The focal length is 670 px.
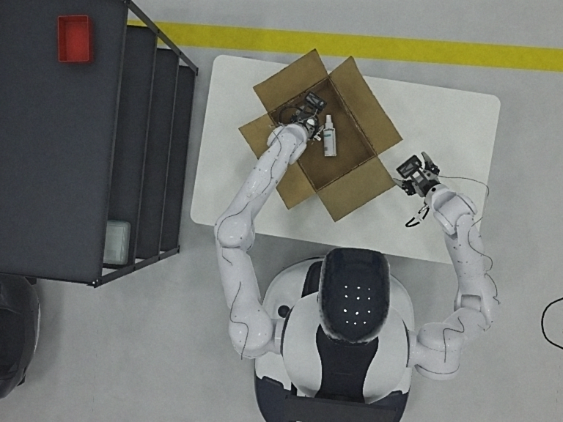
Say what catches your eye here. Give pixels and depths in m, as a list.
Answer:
- white spray bottle (329, 152): 2.279 m
- red tray (78, 46): 1.892 m

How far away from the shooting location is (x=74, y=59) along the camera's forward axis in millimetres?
1894

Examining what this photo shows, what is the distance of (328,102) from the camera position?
7.593 feet

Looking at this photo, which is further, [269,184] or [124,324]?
[124,324]

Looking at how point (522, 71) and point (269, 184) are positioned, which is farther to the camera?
point (522, 71)

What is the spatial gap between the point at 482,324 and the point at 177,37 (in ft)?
5.956

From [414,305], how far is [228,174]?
3.579 ft

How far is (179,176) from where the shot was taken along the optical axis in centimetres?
292.7

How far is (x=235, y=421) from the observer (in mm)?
2965

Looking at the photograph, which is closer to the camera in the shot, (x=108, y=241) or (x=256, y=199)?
(x=256, y=199)

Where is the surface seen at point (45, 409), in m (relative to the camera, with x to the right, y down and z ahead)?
(-1.053, 0.889, 3.008)

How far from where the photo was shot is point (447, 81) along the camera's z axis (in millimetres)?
2878

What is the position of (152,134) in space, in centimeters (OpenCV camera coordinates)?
(-49.6, -29.4, 258.3)

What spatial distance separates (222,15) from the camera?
2920mm

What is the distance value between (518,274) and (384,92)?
1109mm

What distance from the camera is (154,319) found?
297.1 cm

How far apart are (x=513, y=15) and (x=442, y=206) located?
54.74 inches

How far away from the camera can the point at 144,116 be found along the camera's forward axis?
87.97 inches
